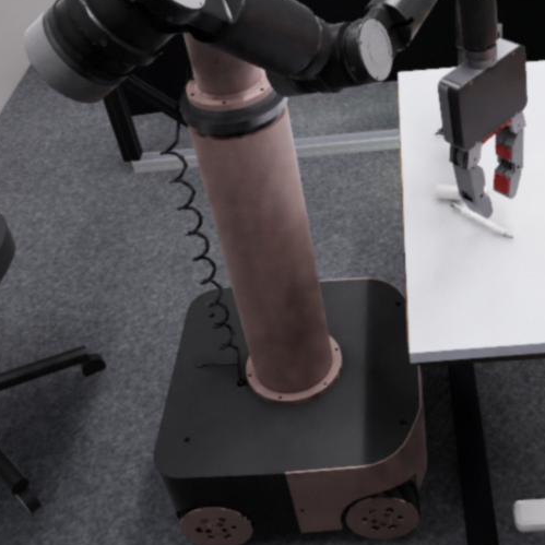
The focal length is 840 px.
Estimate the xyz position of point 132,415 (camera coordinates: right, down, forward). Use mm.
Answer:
(-314, 323, 2021)

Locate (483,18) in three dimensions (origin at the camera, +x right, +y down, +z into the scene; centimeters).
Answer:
(27.7, -33.6, 106.7)

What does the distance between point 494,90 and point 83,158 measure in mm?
1965

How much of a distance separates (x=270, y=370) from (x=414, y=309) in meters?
0.437

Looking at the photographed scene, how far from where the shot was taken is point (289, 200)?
4.482 ft

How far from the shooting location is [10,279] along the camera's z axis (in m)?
2.470

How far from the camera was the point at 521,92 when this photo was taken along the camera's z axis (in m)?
1.199

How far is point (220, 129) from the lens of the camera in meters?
1.242

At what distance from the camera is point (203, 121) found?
125.0 cm

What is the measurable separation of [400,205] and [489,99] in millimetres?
1256

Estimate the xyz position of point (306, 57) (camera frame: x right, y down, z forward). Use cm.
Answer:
(3.6, -23.0, 88.5)

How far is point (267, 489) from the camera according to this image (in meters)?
1.565

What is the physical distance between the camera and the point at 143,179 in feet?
8.957

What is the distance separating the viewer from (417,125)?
1613 mm

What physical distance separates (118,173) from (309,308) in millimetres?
1429

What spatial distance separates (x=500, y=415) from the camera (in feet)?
5.981

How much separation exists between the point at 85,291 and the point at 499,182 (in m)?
1.381
